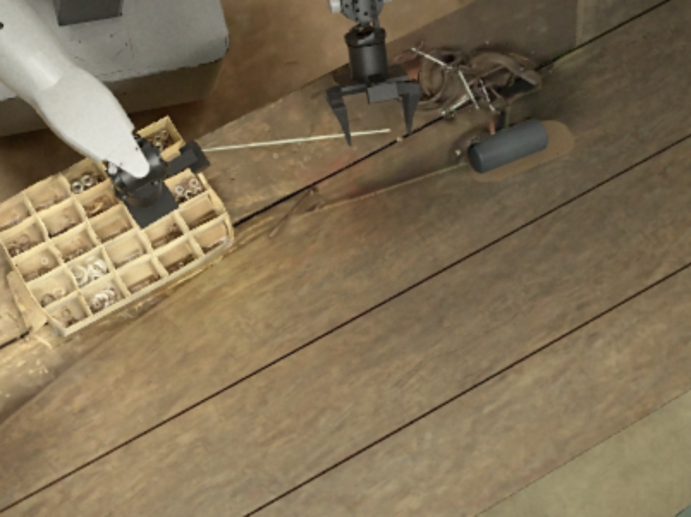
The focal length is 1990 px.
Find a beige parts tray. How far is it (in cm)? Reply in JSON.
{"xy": [153, 260], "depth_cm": 297.1}
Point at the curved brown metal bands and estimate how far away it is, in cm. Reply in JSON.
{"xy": [487, 85], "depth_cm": 314.1}
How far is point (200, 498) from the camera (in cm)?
290.5
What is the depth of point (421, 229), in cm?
307.9
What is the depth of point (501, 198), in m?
3.114
